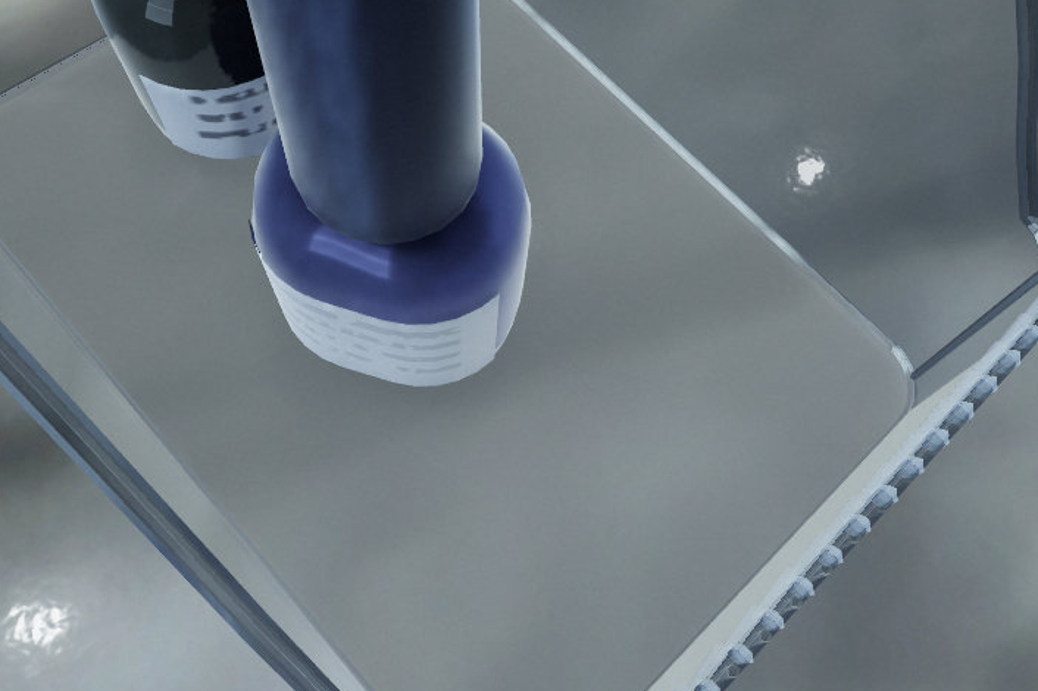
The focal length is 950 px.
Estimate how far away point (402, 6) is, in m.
0.07
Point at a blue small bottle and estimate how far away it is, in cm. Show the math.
Pixel: (407, 321)
Edges: (260, 259), (527, 252)
Size in pixels = sqrt((527 - 260)**2 + (259 - 252)**2) = 267 px
Actual size ~ 3.1 cm
Depth = focal length * actual size / size in pixels = 950 * 3.1 / 267 = 11.0 cm
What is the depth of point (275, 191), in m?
0.10
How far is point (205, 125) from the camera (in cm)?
13.1
